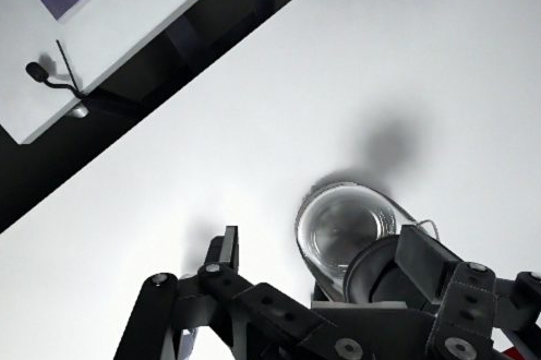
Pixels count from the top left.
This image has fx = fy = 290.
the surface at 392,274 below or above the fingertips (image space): Below
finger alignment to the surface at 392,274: Right 100 millimeters and down 88 millimeters
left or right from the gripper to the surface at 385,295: Right
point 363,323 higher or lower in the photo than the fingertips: Lower
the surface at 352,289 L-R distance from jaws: Right 65 millimeters
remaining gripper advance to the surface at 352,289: 92 millimeters
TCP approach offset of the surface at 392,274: 89 millimeters
